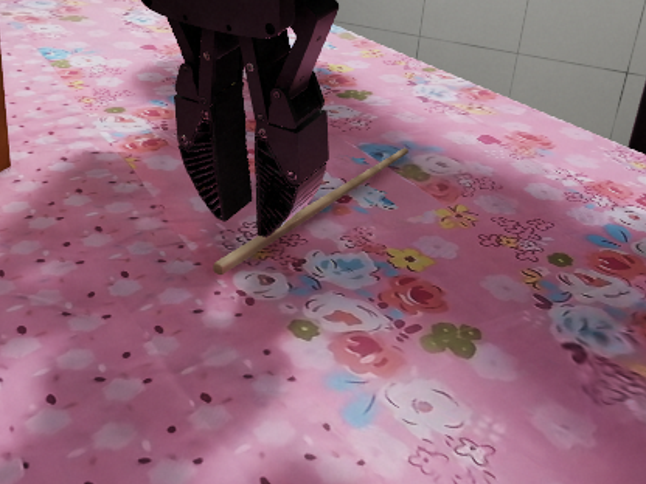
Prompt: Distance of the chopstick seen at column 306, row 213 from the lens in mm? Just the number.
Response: 497

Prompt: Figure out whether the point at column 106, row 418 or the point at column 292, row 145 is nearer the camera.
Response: point at column 106, row 418

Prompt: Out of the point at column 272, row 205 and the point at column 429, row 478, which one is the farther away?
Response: point at column 272, row 205

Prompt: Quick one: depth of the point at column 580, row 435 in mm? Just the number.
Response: 351

